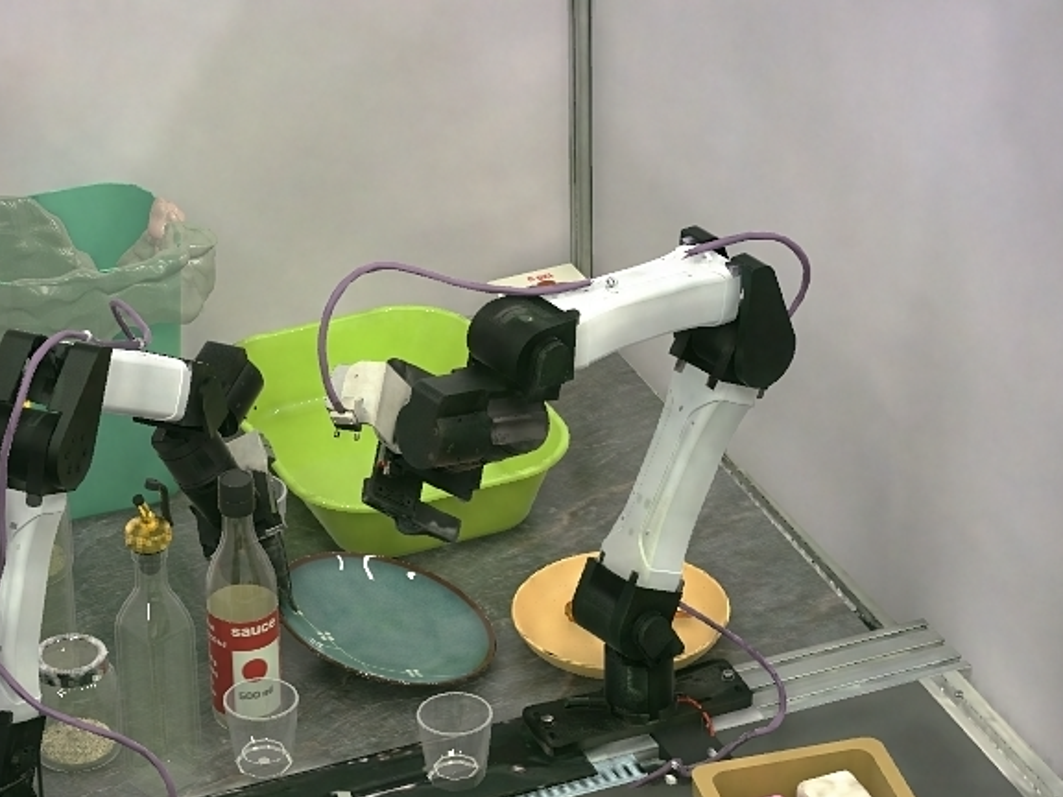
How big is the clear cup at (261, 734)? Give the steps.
True size ≈ 8.9 cm
Edges: (261, 677), (261, 778)
Size in the image = 778 - 677 = 101 px
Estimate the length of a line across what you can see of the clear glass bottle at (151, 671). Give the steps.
True size ≈ 6.8 cm
Edges: (118, 674), (197, 669)
Size in the image = √((197 - 118)² + (674 - 669)²) = 79 px
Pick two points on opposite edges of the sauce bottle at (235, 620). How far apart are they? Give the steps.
True size ≈ 6.3 cm
Edges: (207, 622), (278, 618)
Size in the image = √((278 - 207)² + (622 - 618)²) = 71 px
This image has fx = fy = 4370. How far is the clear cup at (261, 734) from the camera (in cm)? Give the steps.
Distance = focal length · true size / size in the image = 4370 · 8.9 / 101 = 385.1 cm
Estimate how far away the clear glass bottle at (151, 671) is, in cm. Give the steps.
Distance = focal length · true size / size in the image = 4370 · 6.8 / 79 = 376.2 cm
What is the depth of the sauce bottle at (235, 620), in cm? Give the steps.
Distance = focal length · true size / size in the image = 4370 · 6.3 / 71 = 387.8 cm
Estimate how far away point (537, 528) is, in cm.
417.9
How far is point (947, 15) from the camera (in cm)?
371.2
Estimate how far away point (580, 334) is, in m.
3.60
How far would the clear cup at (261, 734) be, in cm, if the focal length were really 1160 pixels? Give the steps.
Distance = focal length · true size / size in the image = 1160 · 8.9 / 101 = 102.2 cm
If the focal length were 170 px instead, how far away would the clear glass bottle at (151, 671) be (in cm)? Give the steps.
Distance = focal length · true size / size in the image = 170 · 6.8 / 79 = 14.6 cm
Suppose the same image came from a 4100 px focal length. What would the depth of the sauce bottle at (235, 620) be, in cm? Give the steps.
Distance = focal length · true size / size in the image = 4100 · 6.3 / 71 = 363.8 cm
